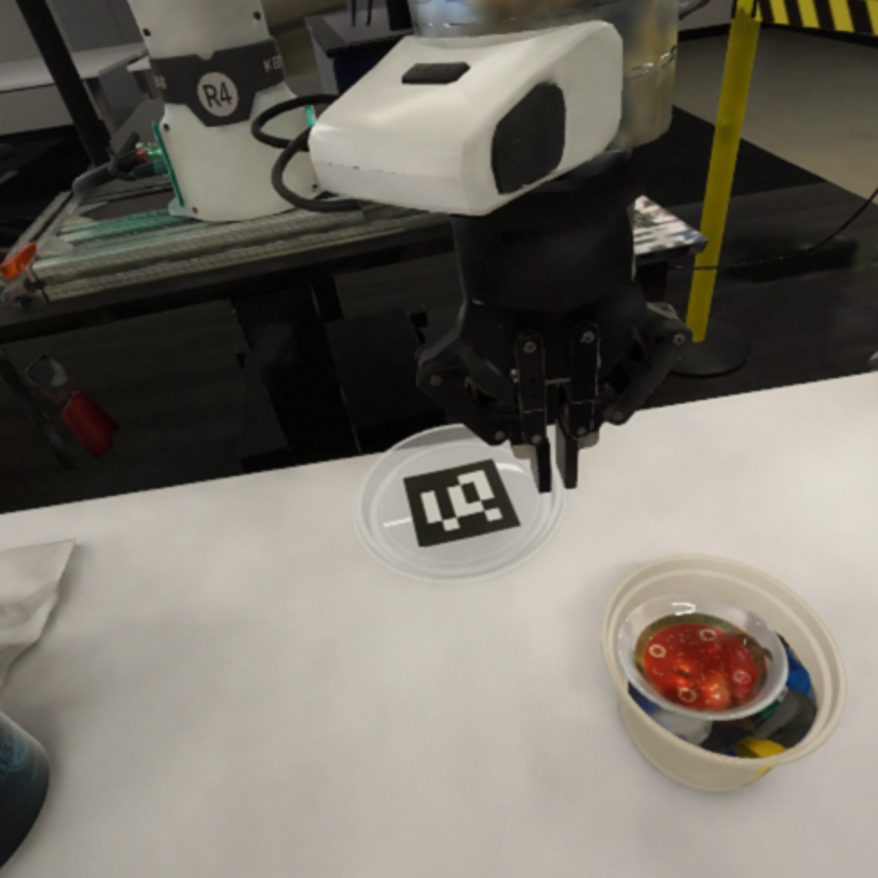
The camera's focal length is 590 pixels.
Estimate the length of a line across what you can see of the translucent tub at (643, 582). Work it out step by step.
True span ≈ 11.4 cm
Edges: (670, 555), (769, 767)
Span in pixels = √((769 − 670)² + (767 − 555)²) = 234 px
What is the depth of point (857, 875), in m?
0.284
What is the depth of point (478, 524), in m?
0.319
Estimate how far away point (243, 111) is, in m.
0.543
